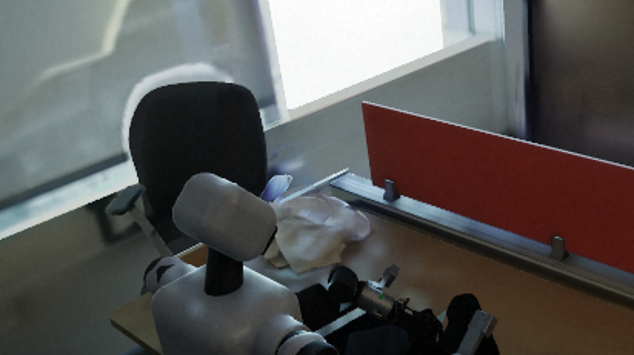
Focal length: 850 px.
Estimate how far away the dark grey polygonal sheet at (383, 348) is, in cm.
224.8
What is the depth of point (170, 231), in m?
3.49
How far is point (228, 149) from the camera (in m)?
3.32
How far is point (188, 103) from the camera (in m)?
3.25
